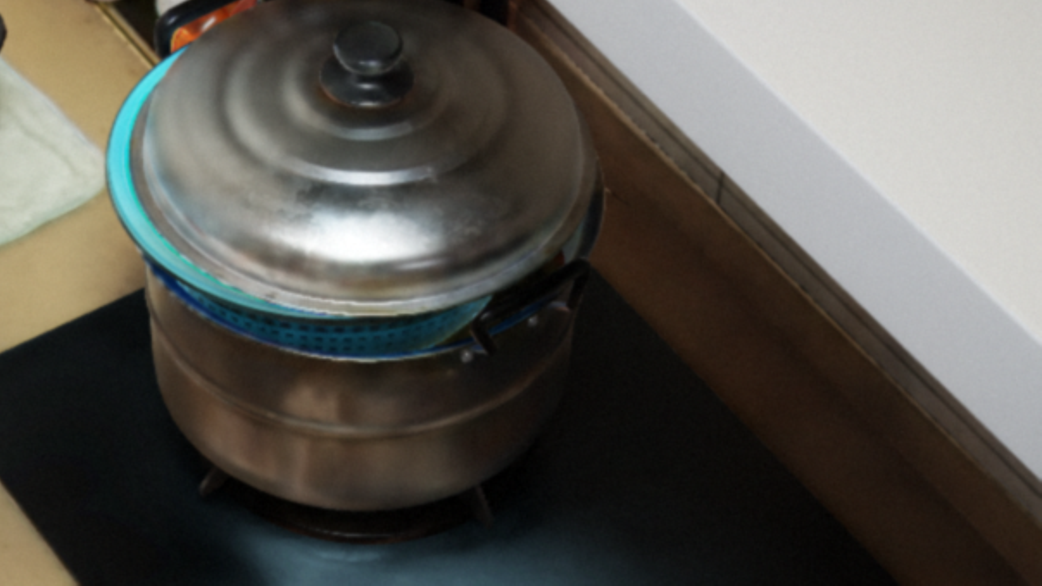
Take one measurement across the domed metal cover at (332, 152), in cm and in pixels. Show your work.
Actual size ≈ 28.3 cm
Endpoints: (127, 152), (595, 152)
Size in the image = 595 - 127 = 468 px
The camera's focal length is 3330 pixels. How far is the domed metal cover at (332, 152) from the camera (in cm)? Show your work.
Distance from the camera = focal length * actual size / size in the image = 3330 * 28.3 / 468 = 201.4 cm
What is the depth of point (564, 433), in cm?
221.2
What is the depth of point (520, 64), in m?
2.032
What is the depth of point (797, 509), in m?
2.175
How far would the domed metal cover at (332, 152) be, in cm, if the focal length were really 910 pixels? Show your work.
Distance from the camera = focal length * actual size / size in the image = 910 * 28.3 / 468 = 55.0 cm
